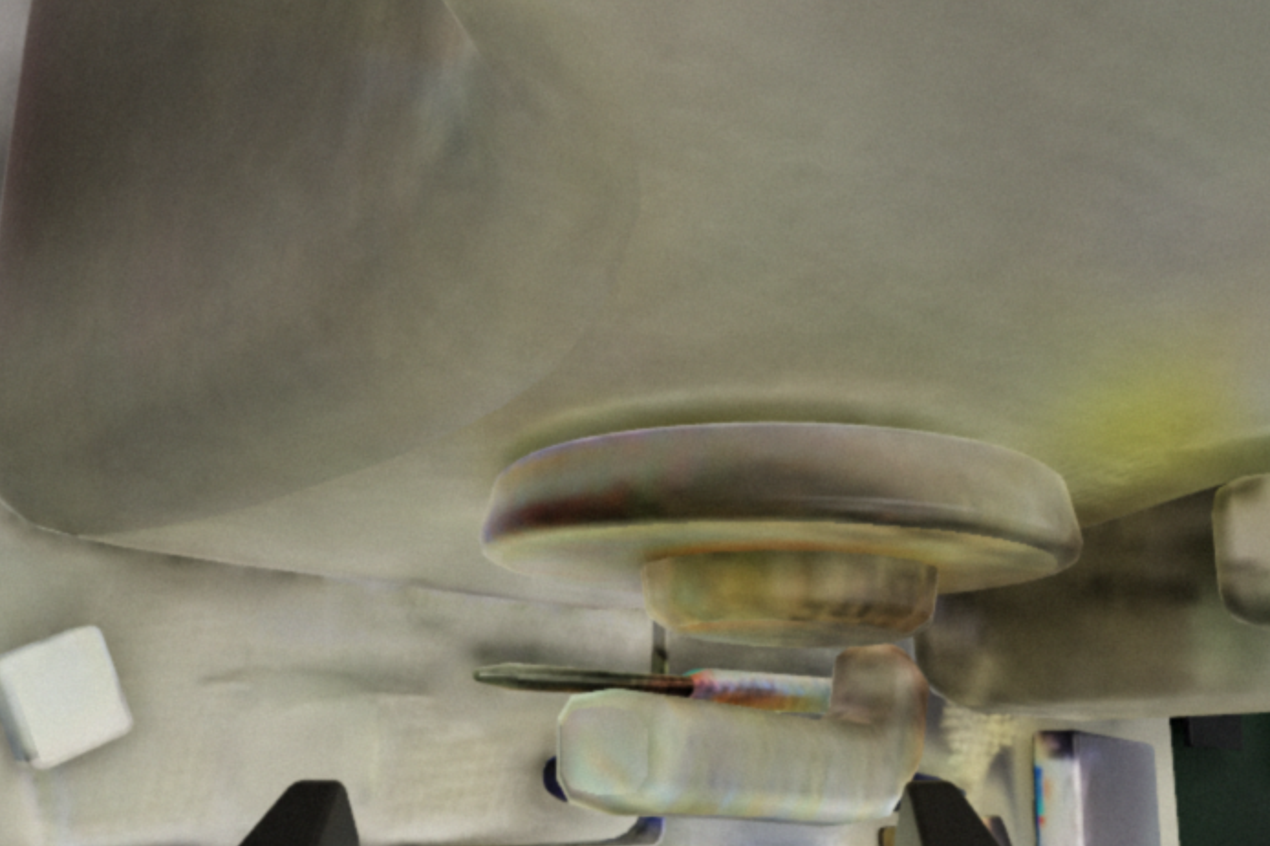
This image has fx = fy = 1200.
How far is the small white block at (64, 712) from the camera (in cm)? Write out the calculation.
Physical size ≈ 1.7 cm
Endpoints: (38, 641), (79, 754)
Size in pixels = √((79 − 38)² + (754 − 641)²) = 120 px
Distance = focal length × physical size / size in pixels = 1200 × 1.7 / 120 = 17.0 cm
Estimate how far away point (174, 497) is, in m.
0.154
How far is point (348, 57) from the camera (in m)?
0.119
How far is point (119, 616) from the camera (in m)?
0.184
